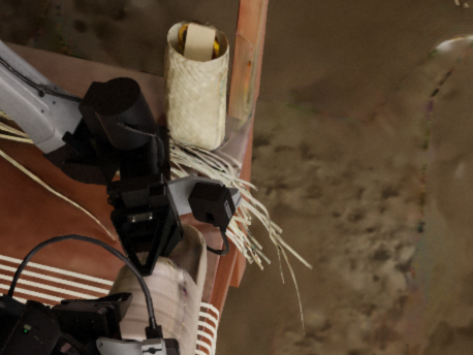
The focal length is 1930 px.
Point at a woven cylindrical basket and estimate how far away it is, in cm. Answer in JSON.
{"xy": [189, 123], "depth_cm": 239.0}
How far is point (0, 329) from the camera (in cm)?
180.1
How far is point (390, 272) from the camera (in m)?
2.84
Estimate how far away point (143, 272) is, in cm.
205.7
